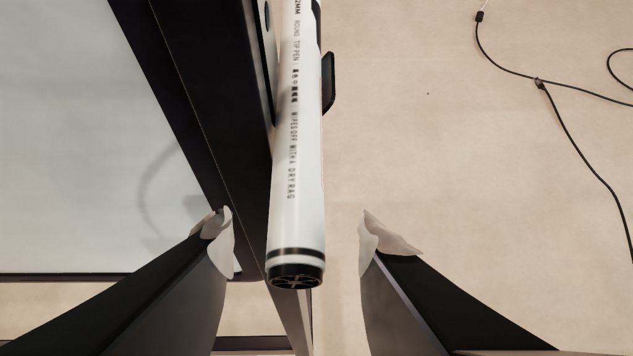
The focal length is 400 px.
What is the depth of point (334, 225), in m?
1.028
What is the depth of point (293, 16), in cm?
14.0
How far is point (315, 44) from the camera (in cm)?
13.6
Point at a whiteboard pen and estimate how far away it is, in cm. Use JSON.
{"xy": [297, 241], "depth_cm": 9.7}
